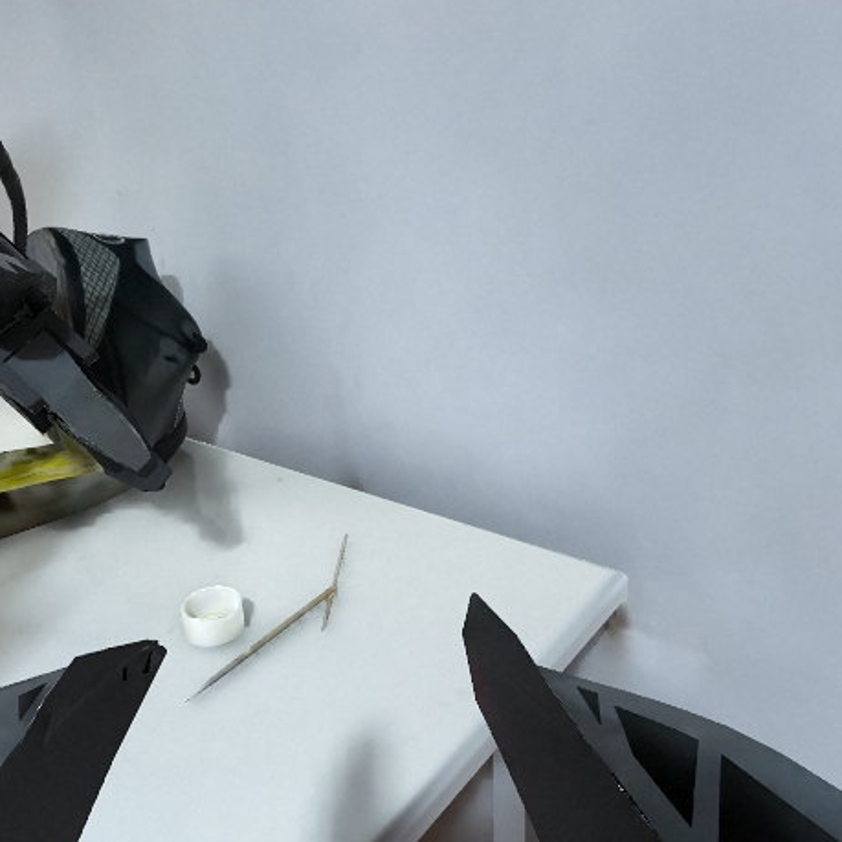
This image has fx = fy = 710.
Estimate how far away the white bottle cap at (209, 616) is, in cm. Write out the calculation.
Physical size ≈ 3.0 cm
Edges: (183, 620), (243, 613)
Size in pixels = √((243 - 183)² + (620 - 613)²) = 60 px
Distance from the camera = focal length × physical size / size in pixels = 710 × 3.0 / 60 = 35.5 cm
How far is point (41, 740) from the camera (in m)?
0.079
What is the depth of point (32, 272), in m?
0.327
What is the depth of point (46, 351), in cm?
32.7
